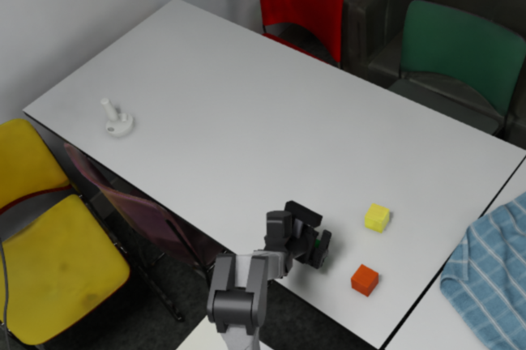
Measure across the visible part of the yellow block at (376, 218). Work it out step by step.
Real size ≈ 6.9 cm
Edge pixels: (372, 229), (381, 205)
Size in pixels = sqrt((381 - 372)^2 + (229 - 205)^2) = 26 px
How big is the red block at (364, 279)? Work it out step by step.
Real size ≈ 6.7 cm
Edge pixels: (358, 291), (371, 269)
Size in pixels = sqrt((371 - 358)^2 + (291 - 269)^2) = 26 px
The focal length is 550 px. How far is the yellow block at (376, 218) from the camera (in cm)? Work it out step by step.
Depth = focal length * real size / size in pixels = 550 * 6.9 / 26 = 146.0 cm
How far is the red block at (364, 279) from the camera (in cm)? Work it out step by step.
Depth = focal length * real size / size in pixels = 550 * 6.7 / 26 = 141.7 cm
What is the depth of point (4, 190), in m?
1.831
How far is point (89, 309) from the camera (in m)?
1.733
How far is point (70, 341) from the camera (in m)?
2.228
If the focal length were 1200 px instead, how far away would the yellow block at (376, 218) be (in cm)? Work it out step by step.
Depth = focal length * real size / size in pixels = 1200 * 6.9 / 26 = 318.5 cm
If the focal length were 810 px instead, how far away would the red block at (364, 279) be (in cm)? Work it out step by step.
Depth = focal length * real size / size in pixels = 810 * 6.7 / 26 = 208.7 cm
